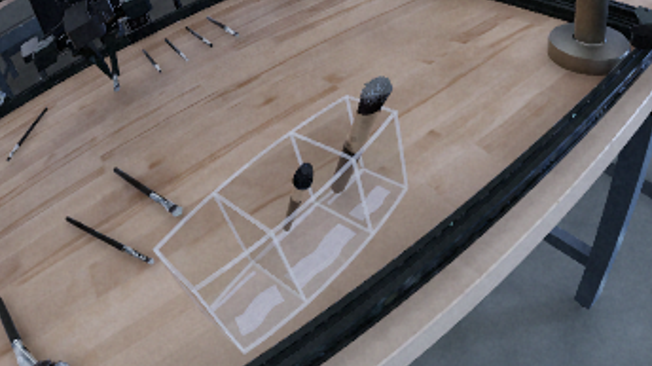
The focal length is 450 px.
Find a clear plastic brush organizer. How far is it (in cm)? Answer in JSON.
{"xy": [243, 291], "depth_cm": 23.5}
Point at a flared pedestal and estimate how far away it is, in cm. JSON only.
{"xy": [577, 52], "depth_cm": 43.9}
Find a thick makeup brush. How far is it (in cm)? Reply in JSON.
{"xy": [364, 120], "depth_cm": 26.3}
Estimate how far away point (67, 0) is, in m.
0.481
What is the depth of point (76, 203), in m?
0.410
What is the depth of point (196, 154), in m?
0.443
